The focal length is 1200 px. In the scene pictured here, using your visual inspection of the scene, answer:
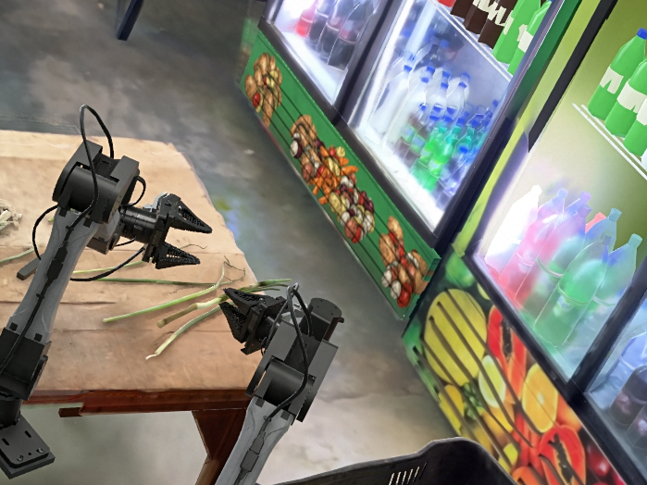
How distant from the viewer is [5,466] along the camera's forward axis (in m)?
1.750

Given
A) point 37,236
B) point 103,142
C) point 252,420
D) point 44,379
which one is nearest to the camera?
point 252,420

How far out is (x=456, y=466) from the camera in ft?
7.106

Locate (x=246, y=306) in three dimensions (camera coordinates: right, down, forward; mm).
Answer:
(-129, 108, 2026)

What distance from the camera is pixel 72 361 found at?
207.6 cm

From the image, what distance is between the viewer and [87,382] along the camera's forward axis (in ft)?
6.718

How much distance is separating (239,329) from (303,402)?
0.406 meters

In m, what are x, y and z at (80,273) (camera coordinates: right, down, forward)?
(-0.464, 0.059, 2.281)

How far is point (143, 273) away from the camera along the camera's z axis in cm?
235.9

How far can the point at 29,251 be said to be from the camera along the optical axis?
2251 mm

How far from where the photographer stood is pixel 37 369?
5.783ft

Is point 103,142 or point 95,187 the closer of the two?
point 95,187

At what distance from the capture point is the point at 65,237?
1.752 metres

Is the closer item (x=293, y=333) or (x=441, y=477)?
(x=293, y=333)

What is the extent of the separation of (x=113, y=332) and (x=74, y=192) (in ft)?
1.605

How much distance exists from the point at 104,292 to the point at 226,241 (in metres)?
0.378

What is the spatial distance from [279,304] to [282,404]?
16.33 inches
